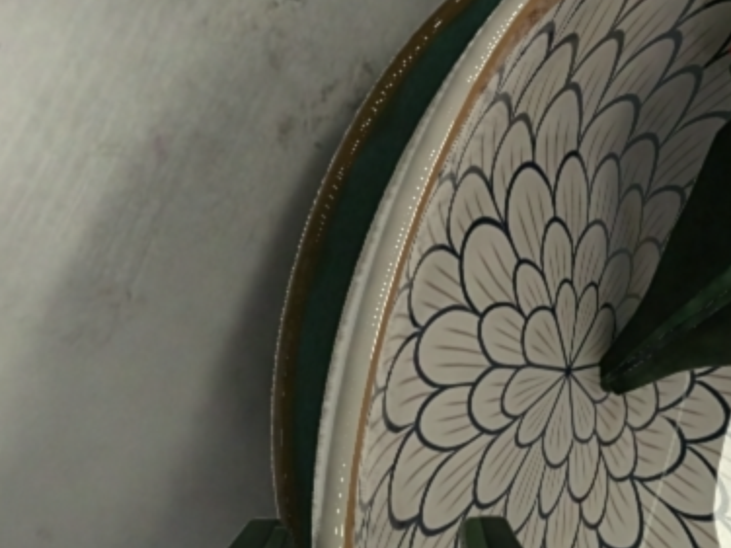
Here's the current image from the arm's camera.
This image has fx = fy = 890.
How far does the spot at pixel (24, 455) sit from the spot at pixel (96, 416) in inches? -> 0.6
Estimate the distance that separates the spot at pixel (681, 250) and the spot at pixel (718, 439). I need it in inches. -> 3.6
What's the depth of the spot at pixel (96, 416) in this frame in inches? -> 7.2
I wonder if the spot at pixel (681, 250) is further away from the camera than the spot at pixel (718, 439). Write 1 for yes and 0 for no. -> 0
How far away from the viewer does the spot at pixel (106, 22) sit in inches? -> 6.7
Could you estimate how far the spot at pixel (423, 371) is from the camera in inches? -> 6.8
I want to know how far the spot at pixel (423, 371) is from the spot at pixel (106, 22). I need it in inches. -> 3.5
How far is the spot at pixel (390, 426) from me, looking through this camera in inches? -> 6.5
